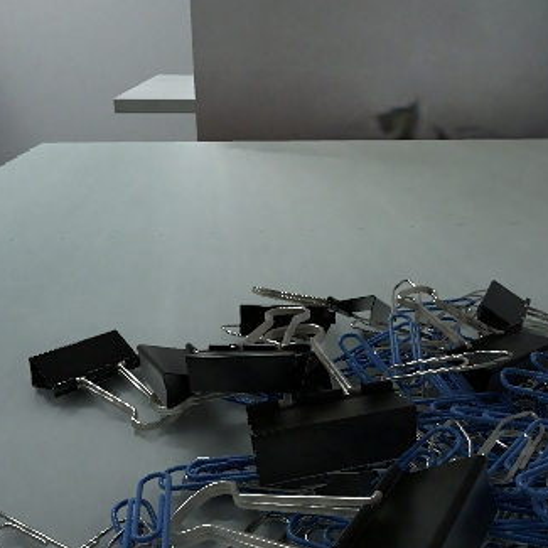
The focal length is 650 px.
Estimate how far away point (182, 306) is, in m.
0.23
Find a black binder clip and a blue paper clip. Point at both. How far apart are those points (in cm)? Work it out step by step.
Black binder clip: at (437, 526), depth ≈ 9.1 cm
Blue paper clip: at (166, 528), depth ≈ 11.1 cm
Gap in the image plane ≈ 4.4 cm
Depth gap = 11.1 − 9.1 = 2.0 cm
Total distance = √(gap in the image plane² + depth gap²) = √(4.4² + 2.0²) = 4.8 cm
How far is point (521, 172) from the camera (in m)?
0.52
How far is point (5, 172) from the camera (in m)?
0.48
